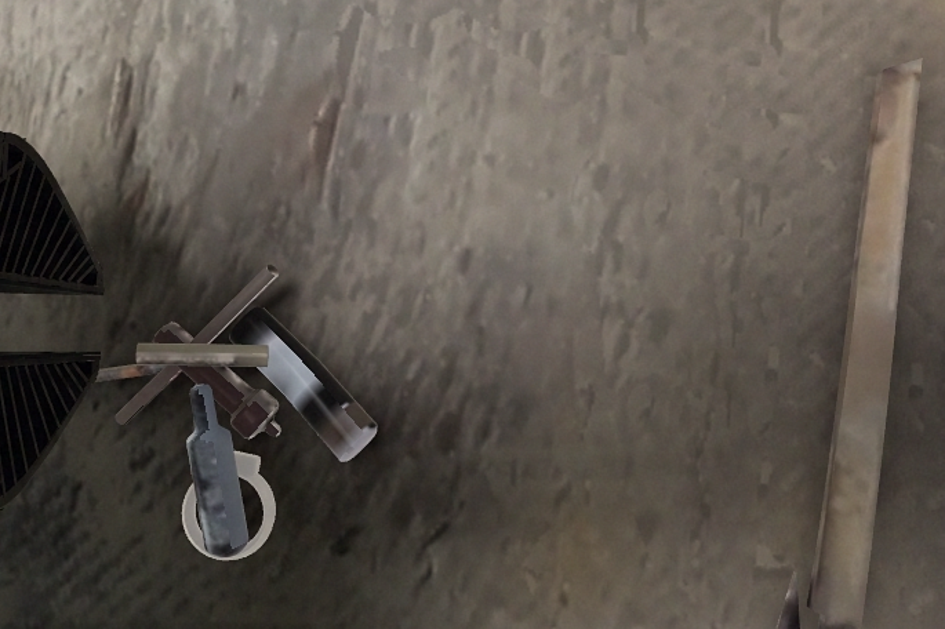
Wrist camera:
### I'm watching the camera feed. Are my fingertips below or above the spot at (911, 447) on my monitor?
Above

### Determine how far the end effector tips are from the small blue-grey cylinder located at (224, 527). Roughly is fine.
Approx. 6 cm

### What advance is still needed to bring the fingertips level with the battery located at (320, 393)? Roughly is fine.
Approx. 3 cm

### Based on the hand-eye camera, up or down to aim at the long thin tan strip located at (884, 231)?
Up

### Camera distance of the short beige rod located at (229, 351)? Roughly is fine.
Approx. 21 cm

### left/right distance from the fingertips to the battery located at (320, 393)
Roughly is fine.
5 cm right

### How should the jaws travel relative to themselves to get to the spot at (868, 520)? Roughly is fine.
17 cm right, 4 cm down, 4 cm forward

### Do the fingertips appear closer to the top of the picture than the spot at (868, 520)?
Yes

